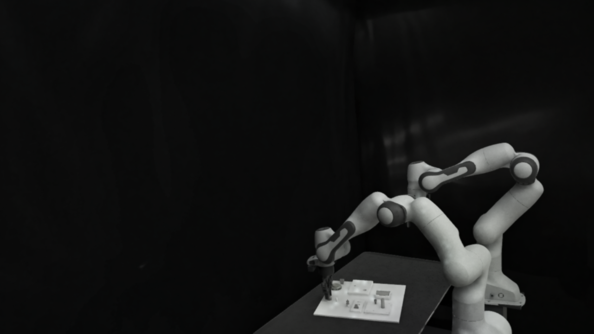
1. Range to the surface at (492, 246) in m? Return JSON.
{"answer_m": 1.98}
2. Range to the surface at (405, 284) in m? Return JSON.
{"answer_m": 2.22}
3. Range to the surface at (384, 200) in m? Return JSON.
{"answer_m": 1.75}
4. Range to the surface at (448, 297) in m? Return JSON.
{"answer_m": 2.50}
